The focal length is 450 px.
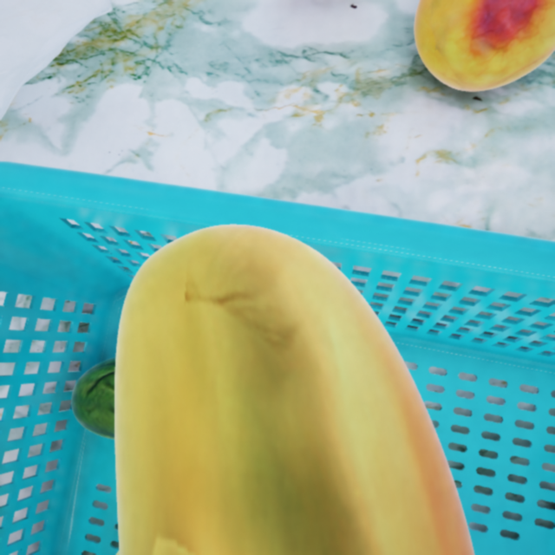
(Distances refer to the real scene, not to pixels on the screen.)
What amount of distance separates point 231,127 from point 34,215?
132 millimetres

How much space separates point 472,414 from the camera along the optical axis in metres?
0.234

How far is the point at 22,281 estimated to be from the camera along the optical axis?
0.207 meters

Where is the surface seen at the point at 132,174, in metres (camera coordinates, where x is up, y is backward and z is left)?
(0.063, -0.277, 0.088)

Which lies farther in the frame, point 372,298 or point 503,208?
point 503,208

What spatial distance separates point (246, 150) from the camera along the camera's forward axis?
0.883 feet

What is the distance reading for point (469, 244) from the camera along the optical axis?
0.143 meters

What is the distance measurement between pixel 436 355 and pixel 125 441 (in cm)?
20.5

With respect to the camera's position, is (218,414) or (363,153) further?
(363,153)

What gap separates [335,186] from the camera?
260 millimetres

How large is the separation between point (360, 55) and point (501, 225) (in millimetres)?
127

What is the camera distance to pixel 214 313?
0.062 metres

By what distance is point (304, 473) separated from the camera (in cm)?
5.5

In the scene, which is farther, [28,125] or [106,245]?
[28,125]

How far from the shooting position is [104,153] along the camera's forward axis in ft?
0.920

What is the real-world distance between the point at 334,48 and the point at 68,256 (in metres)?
0.191

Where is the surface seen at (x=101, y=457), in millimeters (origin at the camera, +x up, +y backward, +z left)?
(-101, -255, 99)

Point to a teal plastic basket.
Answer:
[34, 262]
